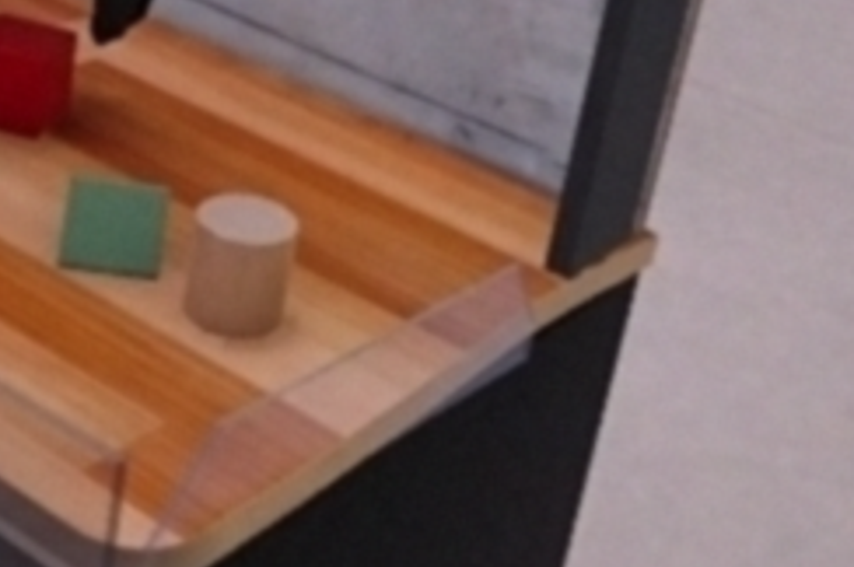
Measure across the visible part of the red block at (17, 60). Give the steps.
Actual size: about 3.8 cm
Opposite edges: (0, 132), (27, 21)
Size in pixels = sqrt((27 - 0)^2 + (132 - 21)^2) = 114 px
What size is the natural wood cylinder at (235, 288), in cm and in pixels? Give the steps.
Actual size: about 4.0 cm
Opposite edges: (228, 339), (250, 196)
Size in pixels = sqrt((250 - 228)^2 + (339 - 196)^2) = 145 px
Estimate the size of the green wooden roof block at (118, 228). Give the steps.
Actual size: about 2.9 cm
Opposite edges: (63, 221), (163, 234)
Size in pixels = sqrt((163 - 63)^2 + (234 - 221)^2) = 101 px
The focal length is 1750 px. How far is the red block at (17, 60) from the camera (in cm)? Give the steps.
Depth = focal length * actual size / size in pixels = 1750 * 3.8 / 114 = 58.3 cm
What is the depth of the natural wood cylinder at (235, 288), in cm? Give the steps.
Depth = focal length * actual size / size in pixels = 1750 * 4.0 / 145 = 48.3 cm
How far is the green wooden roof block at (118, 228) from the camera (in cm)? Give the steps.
Depth = focal length * actual size / size in pixels = 1750 * 2.9 / 101 = 50.2 cm
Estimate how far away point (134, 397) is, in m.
0.444
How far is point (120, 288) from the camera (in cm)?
49.2
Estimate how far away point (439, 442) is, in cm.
49.6
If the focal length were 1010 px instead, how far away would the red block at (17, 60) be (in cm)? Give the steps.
Depth = focal length * actual size / size in pixels = 1010 * 3.8 / 114 = 33.7 cm
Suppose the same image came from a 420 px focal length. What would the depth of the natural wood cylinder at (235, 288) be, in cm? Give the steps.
Depth = focal length * actual size / size in pixels = 420 * 4.0 / 145 = 11.6 cm
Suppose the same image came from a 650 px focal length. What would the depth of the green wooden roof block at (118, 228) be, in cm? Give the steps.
Depth = focal length * actual size / size in pixels = 650 * 2.9 / 101 = 18.7 cm
